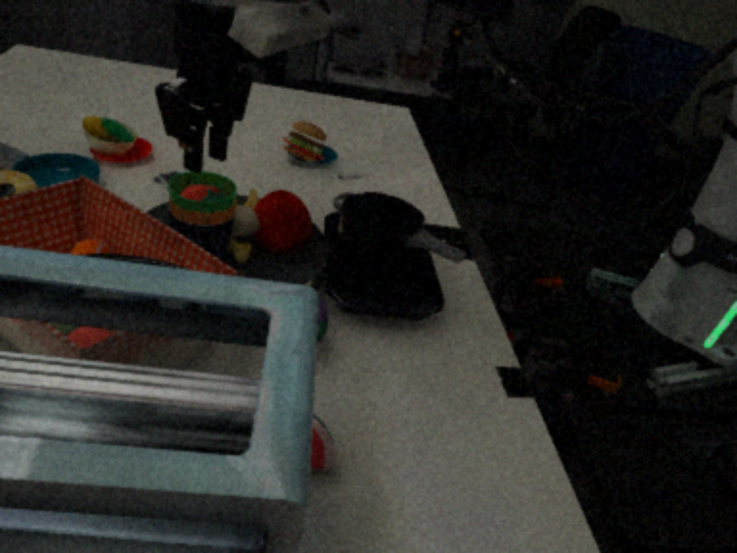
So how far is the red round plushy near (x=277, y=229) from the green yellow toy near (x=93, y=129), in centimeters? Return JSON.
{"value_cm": 38.7}
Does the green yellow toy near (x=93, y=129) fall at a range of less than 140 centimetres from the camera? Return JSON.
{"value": true}
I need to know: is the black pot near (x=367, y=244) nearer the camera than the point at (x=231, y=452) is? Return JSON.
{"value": false}
